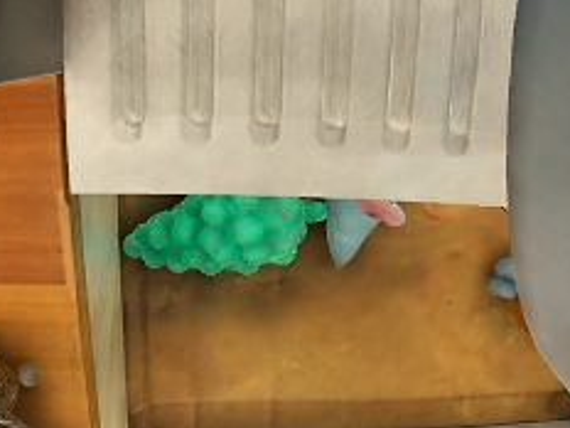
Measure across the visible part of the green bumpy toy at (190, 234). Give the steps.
Physical size ≈ 7.3 cm
Edge pixels: (128, 234), (304, 234)
Size in the image = 304 - 128 = 176 px
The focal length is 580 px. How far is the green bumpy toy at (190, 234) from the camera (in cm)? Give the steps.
Distance = focal length * physical size / size in the image = 580 * 7.3 / 176 = 24.1 cm
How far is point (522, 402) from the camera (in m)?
0.284
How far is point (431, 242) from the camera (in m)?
0.265
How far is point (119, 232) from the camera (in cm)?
25.1
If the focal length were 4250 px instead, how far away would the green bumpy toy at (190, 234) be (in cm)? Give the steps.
Distance = focal length * physical size / size in the image = 4250 * 7.3 / 176 = 176.3 cm
